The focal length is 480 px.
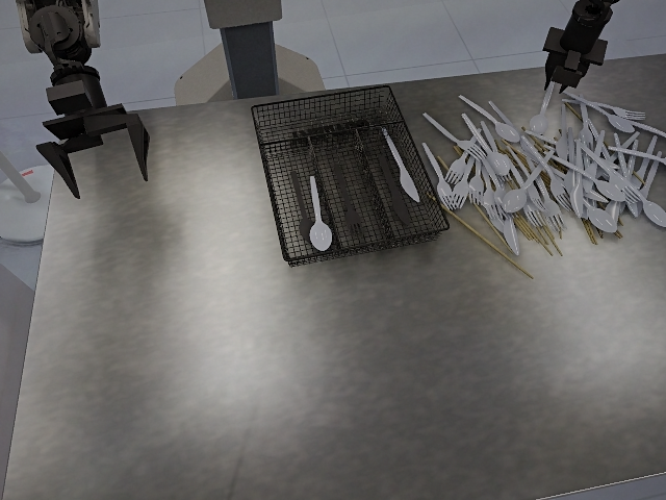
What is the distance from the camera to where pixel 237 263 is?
0.756m

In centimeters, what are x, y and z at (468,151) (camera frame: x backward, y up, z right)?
(-85.5, 17.4, 24.1)

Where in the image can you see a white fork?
[555,211]

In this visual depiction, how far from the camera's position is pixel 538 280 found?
75.1 cm

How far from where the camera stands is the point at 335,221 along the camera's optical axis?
0.795 m

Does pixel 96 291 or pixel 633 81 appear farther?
pixel 633 81

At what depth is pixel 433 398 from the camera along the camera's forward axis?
2.156ft

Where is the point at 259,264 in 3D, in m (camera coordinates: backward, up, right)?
(-0.755, -0.022, -0.115)

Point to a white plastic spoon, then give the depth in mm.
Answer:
(541, 124), 906 mm

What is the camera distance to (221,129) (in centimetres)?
89.5

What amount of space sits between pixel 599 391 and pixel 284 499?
1.472 ft

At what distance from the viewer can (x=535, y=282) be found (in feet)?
2.458

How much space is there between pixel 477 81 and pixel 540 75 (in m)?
0.136

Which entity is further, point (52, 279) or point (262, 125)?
point (262, 125)

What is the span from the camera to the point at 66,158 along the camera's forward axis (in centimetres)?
67.5

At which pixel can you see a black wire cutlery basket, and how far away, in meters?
[402, 213], 0.803 meters

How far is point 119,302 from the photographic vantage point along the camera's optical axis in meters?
0.718

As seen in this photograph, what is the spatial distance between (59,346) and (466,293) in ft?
1.960

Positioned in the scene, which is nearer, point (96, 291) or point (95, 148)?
point (96, 291)

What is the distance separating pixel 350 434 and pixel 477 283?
0.299 m
